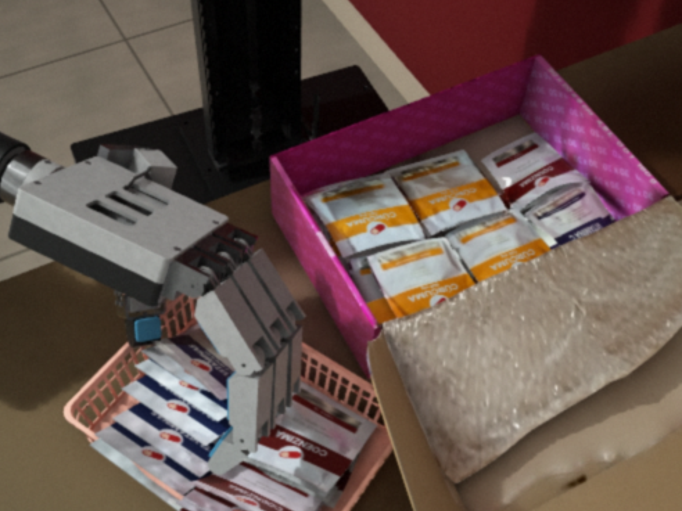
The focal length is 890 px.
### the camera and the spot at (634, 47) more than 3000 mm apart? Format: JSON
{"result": false}

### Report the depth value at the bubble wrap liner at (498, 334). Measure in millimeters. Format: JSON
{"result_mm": 733}

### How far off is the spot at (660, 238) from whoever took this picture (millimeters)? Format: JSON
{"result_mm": 785}

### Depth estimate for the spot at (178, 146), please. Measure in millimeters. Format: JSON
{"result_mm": 1457}

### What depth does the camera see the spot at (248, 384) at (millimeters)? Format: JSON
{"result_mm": 588}

